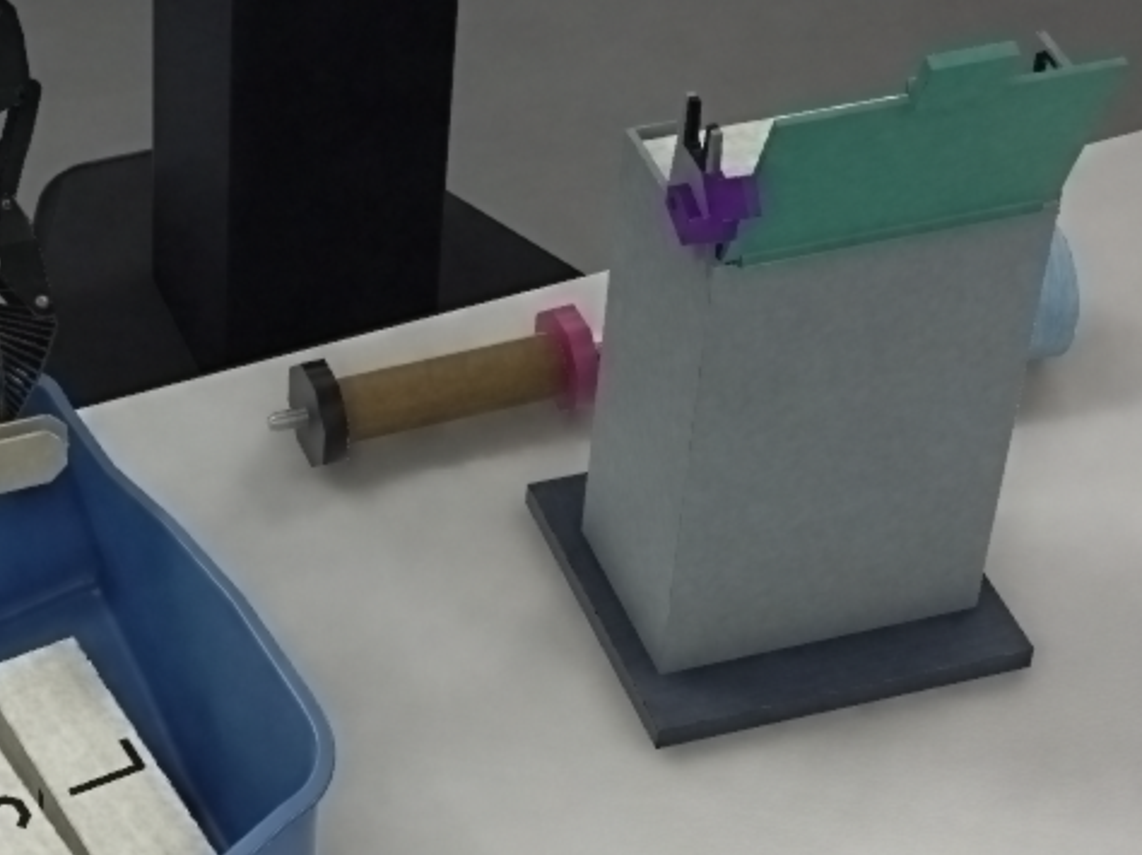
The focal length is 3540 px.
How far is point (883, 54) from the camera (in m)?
3.223
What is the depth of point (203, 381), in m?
1.691
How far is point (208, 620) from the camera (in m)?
1.427
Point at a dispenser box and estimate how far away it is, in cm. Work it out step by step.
Pixel: (767, 545)
Endpoints: (600, 350), (1016, 416)
Span in the image = √((1016 − 600)² + (416 − 350)²) = 421 px
Real span ≈ 17.6 cm
Depth = focal length × real span ÷ span in the image = 3540 × 17.6 ÷ 421 = 148.0 cm
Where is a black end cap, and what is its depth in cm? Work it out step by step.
Pixel: (312, 386)
Endpoints: (295, 366), (317, 466)
Span in the image = √((317 − 295)² + (466 − 366)²) = 102 px
Real span ≈ 4.8 cm
Depth = focal length × real span ÷ span in the image = 3540 × 4.8 ÷ 102 = 166.6 cm
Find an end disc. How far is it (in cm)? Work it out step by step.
Pixel: (574, 357)
Endpoints: (557, 308), (582, 407)
Span in the image = √((582 − 557)² + (407 − 308)²) = 102 px
Real span ≈ 4.8 cm
Depth = focal length × real span ÷ span in the image = 3540 × 4.8 ÷ 102 = 166.6 cm
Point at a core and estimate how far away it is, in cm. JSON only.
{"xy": [403, 388], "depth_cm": 163.4}
